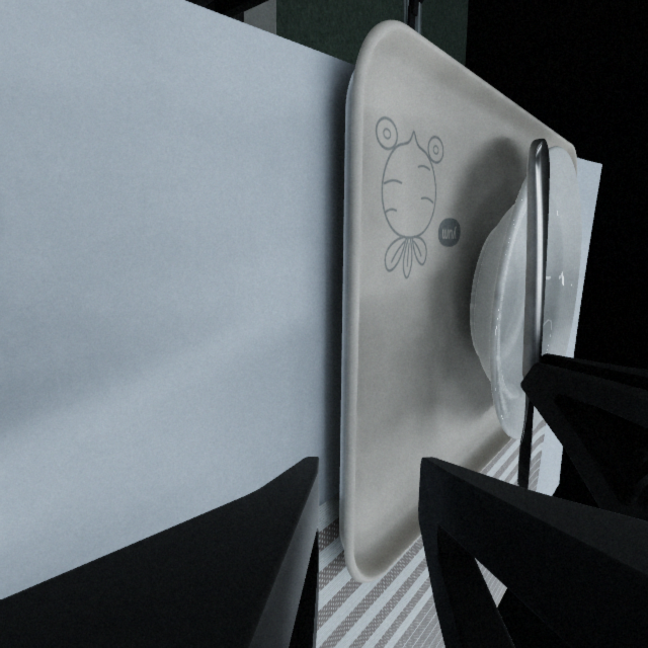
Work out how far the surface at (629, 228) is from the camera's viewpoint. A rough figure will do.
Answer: About 1.43 m.
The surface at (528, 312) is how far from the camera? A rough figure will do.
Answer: About 0.20 m.
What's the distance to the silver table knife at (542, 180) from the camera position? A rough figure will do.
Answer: About 0.17 m.
